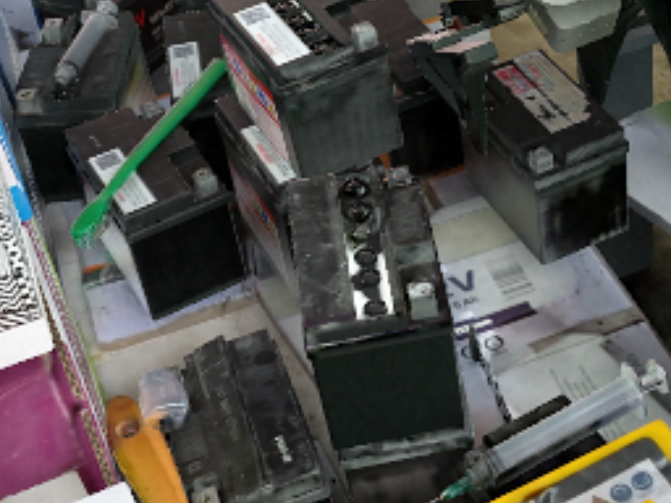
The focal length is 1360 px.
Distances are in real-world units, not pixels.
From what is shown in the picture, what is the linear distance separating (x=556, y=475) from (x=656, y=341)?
339 mm

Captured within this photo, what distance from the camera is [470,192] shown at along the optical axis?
3.154ft

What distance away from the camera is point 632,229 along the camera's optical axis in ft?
4.31

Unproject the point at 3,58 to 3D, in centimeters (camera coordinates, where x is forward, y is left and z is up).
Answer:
(105.7, 24.4, 14.5)

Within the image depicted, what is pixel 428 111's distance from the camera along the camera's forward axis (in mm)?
943

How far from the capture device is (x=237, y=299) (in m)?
0.92

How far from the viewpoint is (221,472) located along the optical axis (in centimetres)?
69.5

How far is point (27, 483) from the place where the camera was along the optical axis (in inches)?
20.43

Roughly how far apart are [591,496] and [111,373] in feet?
1.48

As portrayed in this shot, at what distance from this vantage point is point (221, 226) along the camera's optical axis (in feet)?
2.93

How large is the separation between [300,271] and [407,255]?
53 millimetres

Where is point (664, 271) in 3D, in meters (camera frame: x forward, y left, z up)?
(1.362, -0.336, -0.021)

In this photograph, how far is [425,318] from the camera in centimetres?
64.3
